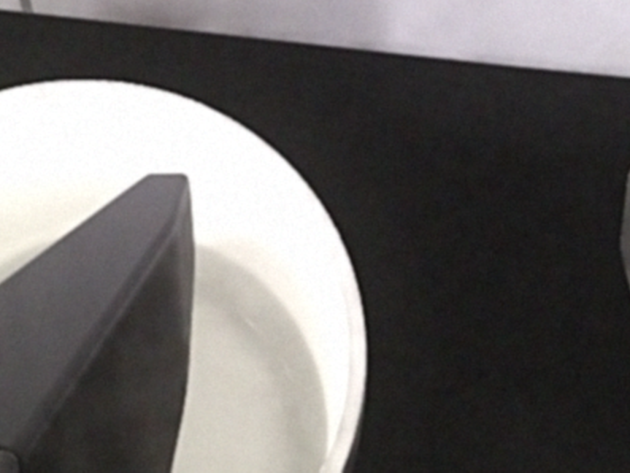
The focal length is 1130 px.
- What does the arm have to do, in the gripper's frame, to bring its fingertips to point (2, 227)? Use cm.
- 7 cm left, 6 cm down and 10 cm forward
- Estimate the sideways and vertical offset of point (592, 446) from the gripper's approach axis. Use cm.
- 5 cm right and 11 cm down
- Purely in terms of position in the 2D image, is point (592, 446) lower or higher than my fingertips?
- Lower
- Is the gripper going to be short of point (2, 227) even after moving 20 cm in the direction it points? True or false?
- False
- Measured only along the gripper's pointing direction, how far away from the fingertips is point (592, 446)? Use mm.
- Approximately 94 mm
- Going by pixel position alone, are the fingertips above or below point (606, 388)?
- Above
